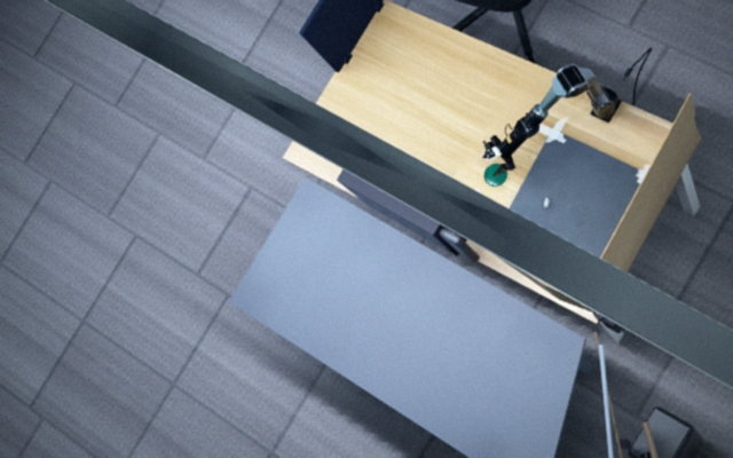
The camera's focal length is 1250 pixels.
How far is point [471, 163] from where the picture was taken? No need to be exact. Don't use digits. four hundred sixty-eight centimetres
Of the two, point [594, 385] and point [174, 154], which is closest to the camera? point [594, 385]
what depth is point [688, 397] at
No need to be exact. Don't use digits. four hundred ninety-five centimetres
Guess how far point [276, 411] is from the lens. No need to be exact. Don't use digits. five hundred fifty centimetres
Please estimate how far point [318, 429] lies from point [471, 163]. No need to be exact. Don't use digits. one hundred forty-six centimetres
